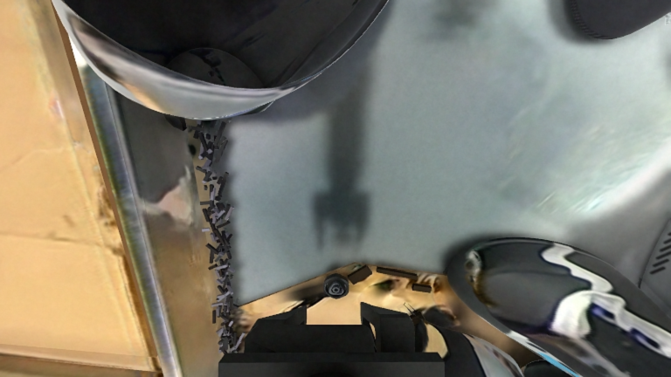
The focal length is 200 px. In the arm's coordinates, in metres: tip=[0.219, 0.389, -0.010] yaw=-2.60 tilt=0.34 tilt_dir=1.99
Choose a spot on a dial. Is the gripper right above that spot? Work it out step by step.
Dial: pixel (340, 285)
Going straight down, the gripper lands at: (335, 283)
Gap right in the picture ≈ 0.005 m
Gap up in the picture ≈ -0.003 m
Picture right, in the arm's axes = (cos(yaw), sin(yaw)) = (cos(-2.60), sin(-2.60)) = (-0.857, -0.516)
Picture up, in the arm's axes = (-sin(yaw), cos(yaw)) = (0.516, -0.857)
Move = gap right × picture right + gap up × picture up = 0.005 × (-0.857, -0.516) + (-0.003) × (0.516, -0.857) = (-0.006, 0.000) m
New position = tip + move = (0.219, 0.389) + (-0.006, 0.000) = (0.213, 0.389) m
Length of the move = √((-0.006)² + 0.000²) = 0.006 m
Lined up (within 0.02 m)? 0.006 < 0.02, so yes
